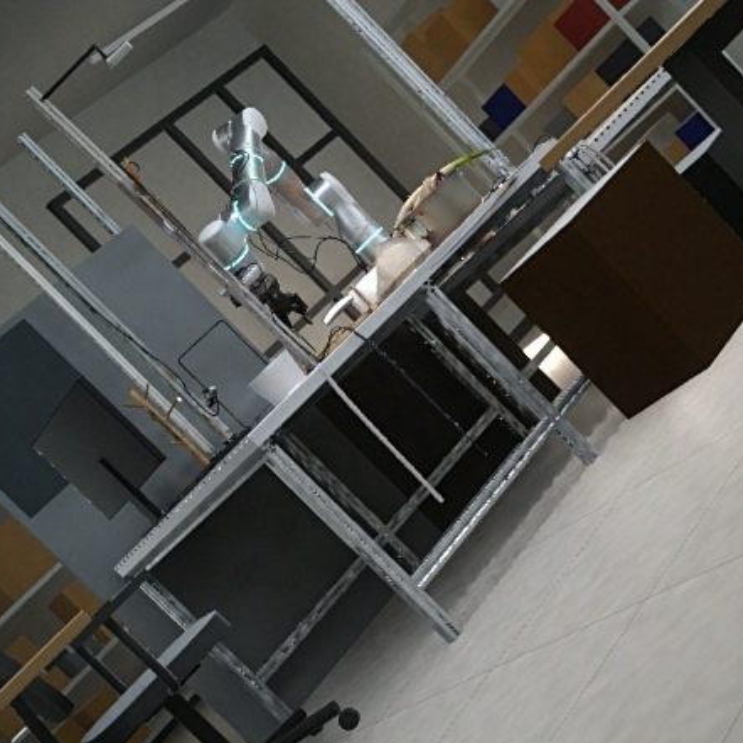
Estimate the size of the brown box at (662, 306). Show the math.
Physical size ~ 58.2 cm
Opposite edges: (569, 209), (714, 360)
Size in the image = sqrt((714 - 569)**2 + (360 - 209)**2) = 209 px
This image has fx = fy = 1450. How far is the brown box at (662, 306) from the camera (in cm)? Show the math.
Distance = focal length * physical size / size in the image = 1450 * 58.2 / 209 = 403.8 cm
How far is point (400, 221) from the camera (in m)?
4.484
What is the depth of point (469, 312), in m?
5.741
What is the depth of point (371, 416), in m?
5.339
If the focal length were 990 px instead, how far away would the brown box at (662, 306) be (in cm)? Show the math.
Distance = focal length * physical size / size in the image = 990 * 58.2 / 209 = 275.7 cm
